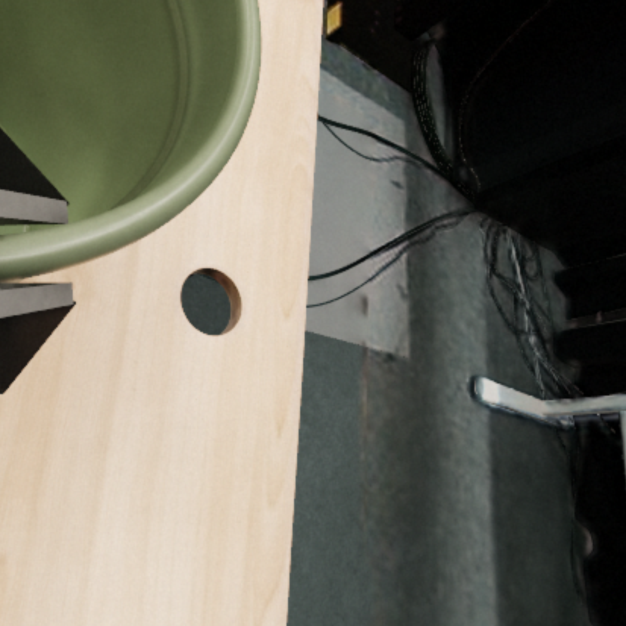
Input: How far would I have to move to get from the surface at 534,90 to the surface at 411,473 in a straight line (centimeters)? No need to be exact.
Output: 108
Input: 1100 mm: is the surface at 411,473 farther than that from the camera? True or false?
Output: True
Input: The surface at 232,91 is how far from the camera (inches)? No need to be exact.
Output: 7
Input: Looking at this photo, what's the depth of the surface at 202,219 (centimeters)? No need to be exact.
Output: 42
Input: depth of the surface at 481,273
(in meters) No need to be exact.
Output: 1.79
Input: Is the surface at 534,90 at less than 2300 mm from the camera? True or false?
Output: True
